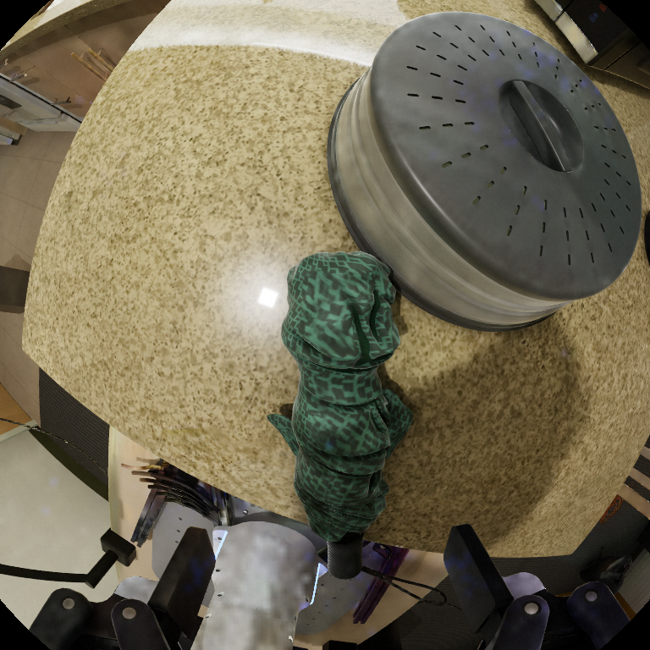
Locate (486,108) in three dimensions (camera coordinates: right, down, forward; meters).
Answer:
(0.087, -0.117, 0.111)

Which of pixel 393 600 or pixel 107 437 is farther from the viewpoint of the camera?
pixel 107 437

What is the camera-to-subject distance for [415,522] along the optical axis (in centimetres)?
22.9

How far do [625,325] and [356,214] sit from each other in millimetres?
311

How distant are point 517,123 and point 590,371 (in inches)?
9.37

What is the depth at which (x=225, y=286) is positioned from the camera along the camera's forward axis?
0.21 metres

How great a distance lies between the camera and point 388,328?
6.09 inches

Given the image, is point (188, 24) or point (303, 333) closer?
point (303, 333)

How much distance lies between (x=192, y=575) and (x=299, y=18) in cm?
40.7

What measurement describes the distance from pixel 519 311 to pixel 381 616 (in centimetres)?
70.6

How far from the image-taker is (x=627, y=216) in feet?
0.36

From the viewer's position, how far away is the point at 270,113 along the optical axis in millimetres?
195

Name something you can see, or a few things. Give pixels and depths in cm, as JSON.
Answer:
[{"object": "gray collapsible microwave cover", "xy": [531, 228], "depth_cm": 11.7}]

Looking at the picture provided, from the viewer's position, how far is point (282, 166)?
0.20m

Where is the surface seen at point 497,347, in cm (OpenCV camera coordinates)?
(13.8, 1.8, 20.7)

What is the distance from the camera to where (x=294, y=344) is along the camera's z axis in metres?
0.17

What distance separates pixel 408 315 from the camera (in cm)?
20.8
